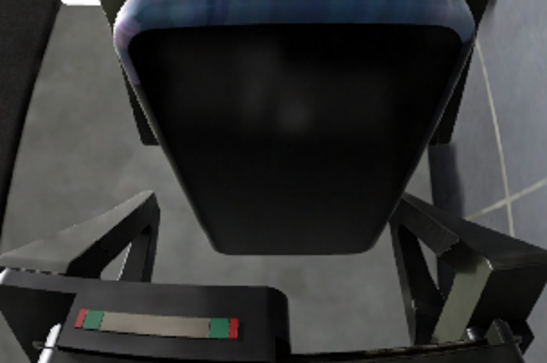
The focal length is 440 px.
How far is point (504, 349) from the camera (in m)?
0.07
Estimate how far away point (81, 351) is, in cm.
7.4
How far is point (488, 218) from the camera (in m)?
0.31
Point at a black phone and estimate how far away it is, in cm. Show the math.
Position in the image: (270, 97)
Opposite edges: (145, 117), (440, 117)
Span in the image = 440 - 145 = 295 px
Physical span ≈ 7.4 cm
Depth = focal length × physical span / span in the image = 440 × 7.4 / 295 = 11.0 cm
